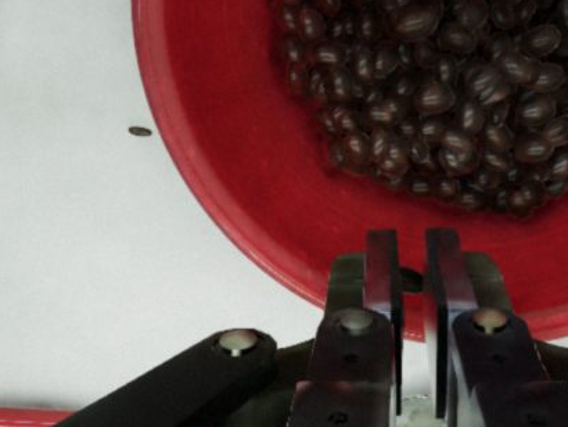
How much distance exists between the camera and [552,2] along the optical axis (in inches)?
8.28

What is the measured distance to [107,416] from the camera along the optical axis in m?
0.110

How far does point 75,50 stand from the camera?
0.798 feet

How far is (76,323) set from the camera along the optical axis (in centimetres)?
27.0

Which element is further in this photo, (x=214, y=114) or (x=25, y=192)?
(x=25, y=192)

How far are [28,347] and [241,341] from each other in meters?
0.172

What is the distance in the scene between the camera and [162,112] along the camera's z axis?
190 mm

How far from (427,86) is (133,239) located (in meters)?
0.106

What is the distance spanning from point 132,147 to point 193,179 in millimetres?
63

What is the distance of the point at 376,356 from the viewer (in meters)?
0.118

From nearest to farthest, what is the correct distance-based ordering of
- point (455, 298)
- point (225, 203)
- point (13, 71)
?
point (455, 298), point (225, 203), point (13, 71)

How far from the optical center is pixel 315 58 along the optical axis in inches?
8.78

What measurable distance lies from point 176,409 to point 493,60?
0.140m

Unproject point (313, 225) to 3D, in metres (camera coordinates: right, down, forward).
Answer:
(0.008, 0.003, 0.212)

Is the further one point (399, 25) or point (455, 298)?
point (399, 25)

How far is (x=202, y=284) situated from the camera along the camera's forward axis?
26.1 centimetres

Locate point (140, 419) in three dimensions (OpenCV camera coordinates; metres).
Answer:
(-0.018, 0.027, 0.109)

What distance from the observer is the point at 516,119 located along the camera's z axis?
0.224 meters

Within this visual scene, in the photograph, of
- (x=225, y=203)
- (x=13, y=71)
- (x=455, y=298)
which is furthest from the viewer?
(x=13, y=71)

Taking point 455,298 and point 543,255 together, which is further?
point 543,255

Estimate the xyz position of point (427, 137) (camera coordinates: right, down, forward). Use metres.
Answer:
(0.040, -0.021, 0.219)

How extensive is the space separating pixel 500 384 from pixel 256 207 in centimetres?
10.8

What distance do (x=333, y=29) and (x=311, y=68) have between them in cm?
1.3
